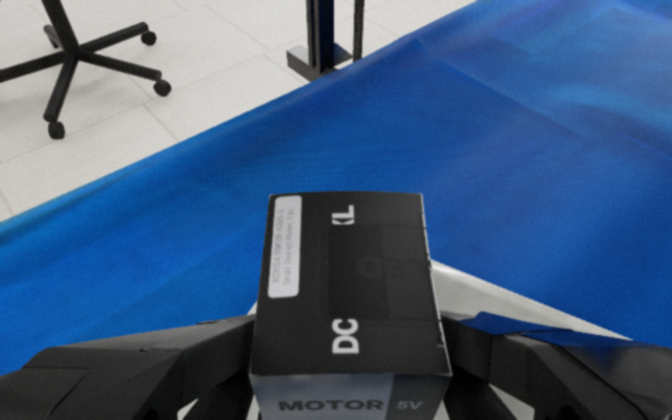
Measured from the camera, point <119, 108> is 66.1 inches away.
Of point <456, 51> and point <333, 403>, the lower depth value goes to point <333, 403>.
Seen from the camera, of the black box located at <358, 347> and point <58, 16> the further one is point <58, 16>.
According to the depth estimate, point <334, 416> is 5.2 inches from the camera.
